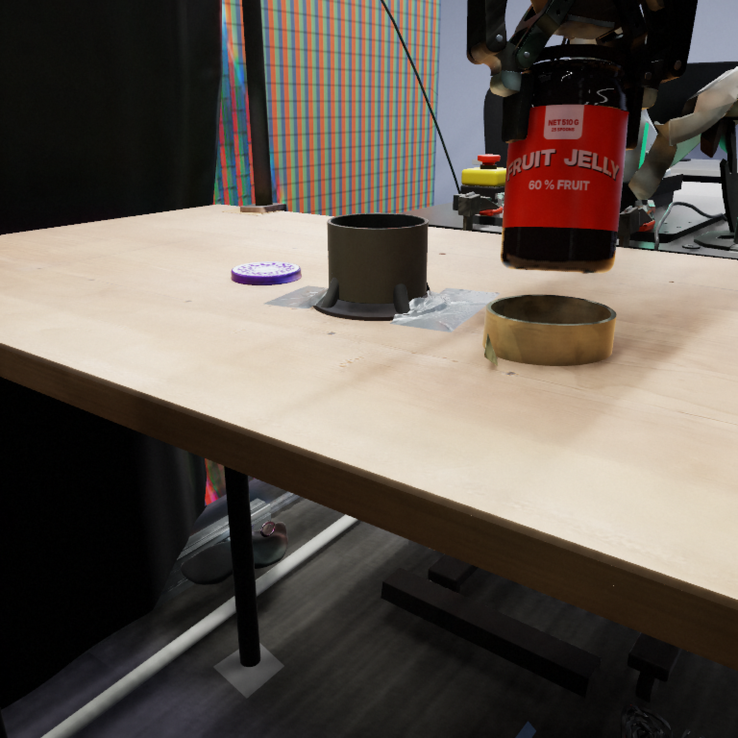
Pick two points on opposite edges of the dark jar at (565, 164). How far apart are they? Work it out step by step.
Actual size ≈ 13.0 cm
Edge pixels: (554, 270), (578, 44)
Size in the image = √((578 − 554)² + (270 − 44)²) = 227 px
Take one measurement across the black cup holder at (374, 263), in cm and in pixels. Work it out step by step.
Actual size ≈ 7.6 cm
Edge pixels: (328, 267), (426, 267)
Size in the image = 426 − 328 = 98 px
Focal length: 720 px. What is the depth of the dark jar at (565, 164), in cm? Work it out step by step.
Depth = focal length × actual size ÷ size in the image = 720 × 13.0 ÷ 227 = 41.2 cm
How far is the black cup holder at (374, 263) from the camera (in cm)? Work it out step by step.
Depth = focal length × actual size ÷ size in the image = 720 × 7.6 ÷ 98 = 55.8 cm
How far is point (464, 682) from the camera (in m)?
1.34
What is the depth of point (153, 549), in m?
1.28
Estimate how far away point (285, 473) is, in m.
0.35
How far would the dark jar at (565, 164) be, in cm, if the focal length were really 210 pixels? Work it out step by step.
Depth = focal length × actual size ÷ size in the image = 210 × 13.0 ÷ 227 = 12.0 cm
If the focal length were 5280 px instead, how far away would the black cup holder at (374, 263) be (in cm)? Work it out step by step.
Depth = focal length × actual size ÷ size in the image = 5280 × 7.6 ÷ 98 = 409.5 cm
